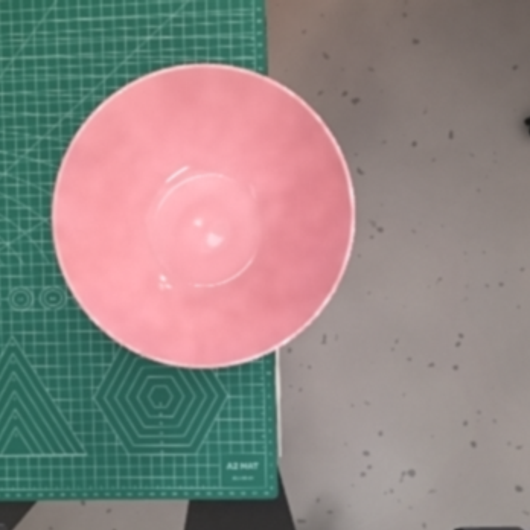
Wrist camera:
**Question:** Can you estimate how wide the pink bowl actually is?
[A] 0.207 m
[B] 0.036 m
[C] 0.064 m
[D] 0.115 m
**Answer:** A

